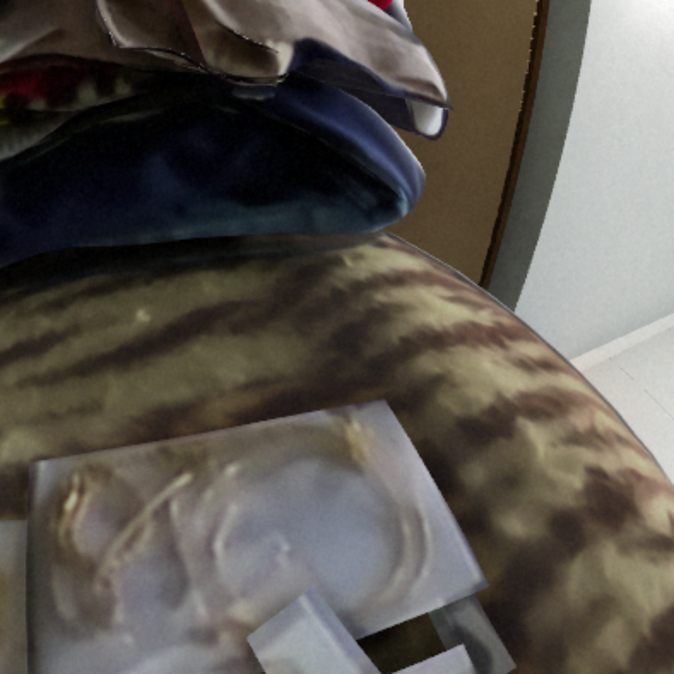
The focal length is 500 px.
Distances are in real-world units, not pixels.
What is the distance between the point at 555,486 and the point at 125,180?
0.458 feet

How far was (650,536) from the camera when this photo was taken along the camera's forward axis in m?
0.098

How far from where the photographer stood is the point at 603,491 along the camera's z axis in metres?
0.107

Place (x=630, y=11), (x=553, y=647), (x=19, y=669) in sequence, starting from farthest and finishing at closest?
(x=630, y=11) → (x=553, y=647) → (x=19, y=669)

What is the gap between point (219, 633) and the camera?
6.8 cm

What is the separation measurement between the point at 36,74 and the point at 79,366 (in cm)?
8.6

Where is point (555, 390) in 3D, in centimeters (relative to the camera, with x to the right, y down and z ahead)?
(6.2, 1.4, 13.2)

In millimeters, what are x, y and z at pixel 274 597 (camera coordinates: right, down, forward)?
(-9, 42, 73)

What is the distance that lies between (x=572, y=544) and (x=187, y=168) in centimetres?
14.1

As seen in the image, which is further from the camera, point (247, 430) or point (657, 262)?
point (657, 262)

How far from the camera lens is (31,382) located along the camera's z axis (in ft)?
0.365

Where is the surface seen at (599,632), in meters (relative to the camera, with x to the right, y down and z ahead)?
(0.056, 0.056, 0.080)

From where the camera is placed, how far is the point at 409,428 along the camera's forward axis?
0.391 ft

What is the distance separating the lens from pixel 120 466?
0.091 m

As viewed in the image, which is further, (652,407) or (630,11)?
(652,407)

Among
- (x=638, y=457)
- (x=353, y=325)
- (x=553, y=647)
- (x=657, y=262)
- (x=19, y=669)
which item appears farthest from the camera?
(x=657, y=262)

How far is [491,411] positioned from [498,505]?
0.028m

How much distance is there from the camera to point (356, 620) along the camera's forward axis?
74mm

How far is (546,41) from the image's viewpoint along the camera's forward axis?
0.801m

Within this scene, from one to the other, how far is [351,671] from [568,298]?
130.3 cm

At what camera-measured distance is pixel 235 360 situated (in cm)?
12.9

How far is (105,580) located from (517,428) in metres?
0.100

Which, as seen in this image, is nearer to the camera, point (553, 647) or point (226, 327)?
point (553, 647)
